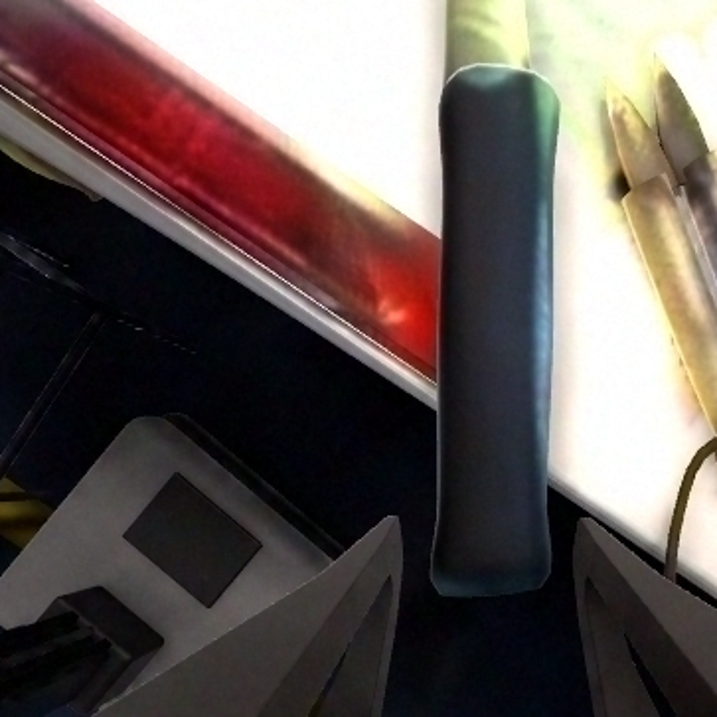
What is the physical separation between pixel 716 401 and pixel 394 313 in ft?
0.291

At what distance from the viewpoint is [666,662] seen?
0.145 ft

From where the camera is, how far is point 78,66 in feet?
0.570

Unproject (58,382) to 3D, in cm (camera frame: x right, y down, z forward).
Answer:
(-46.4, 7.6, 92.4)

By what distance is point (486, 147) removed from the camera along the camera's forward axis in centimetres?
11.4

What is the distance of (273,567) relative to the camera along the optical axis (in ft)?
2.588

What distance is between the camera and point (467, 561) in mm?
90

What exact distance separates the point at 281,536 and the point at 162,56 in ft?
2.510

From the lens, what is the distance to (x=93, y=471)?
0.925 meters

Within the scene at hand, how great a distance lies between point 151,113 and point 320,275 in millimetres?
63

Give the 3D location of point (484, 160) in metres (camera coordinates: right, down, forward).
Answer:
(0.031, -0.041, 0.113)

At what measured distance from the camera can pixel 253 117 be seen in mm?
157

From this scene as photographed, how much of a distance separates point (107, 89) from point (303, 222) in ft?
0.208

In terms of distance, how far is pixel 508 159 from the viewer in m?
0.113

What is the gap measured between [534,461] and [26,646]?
86.5cm

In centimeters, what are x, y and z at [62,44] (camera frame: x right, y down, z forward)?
(-7.1, -7.5, 17.6)

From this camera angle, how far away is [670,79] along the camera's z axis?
127mm
